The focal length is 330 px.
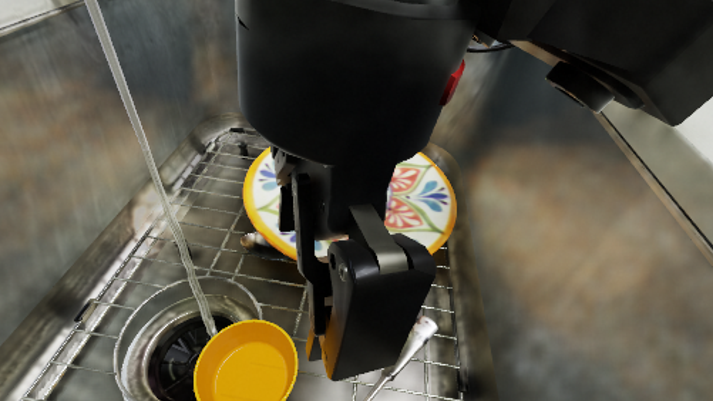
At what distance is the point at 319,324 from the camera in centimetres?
13.5

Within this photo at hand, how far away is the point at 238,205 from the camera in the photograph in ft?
1.421

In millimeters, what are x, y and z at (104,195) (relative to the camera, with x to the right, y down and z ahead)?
(-254, -4, 327)

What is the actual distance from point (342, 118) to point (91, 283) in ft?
1.141

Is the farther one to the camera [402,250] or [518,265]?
[518,265]

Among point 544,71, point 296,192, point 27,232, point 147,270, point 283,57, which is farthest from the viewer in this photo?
point 147,270

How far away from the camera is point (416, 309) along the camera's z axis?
0.107 meters

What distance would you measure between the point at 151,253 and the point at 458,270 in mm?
341

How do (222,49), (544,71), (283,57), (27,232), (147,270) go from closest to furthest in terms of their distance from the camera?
(283,57)
(27,232)
(544,71)
(147,270)
(222,49)

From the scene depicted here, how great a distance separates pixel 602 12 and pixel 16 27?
34.8 cm

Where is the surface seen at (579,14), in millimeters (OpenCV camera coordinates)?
(61, -50, 95)

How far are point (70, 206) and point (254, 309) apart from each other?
0.191 meters

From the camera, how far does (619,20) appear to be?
9.2 centimetres

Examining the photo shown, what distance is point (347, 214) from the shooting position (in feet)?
0.374

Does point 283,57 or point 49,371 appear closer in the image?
point 283,57

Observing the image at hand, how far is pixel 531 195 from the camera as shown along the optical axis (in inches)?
11.31

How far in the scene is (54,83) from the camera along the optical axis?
266 mm

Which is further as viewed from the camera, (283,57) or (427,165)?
(427,165)

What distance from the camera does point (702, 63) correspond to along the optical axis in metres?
0.094

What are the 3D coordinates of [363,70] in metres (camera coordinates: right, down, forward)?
(0.002, -0.032, 0.085)

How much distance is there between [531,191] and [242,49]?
0.871ft

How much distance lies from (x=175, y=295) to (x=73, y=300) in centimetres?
8.4

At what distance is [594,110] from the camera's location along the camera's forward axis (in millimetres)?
116
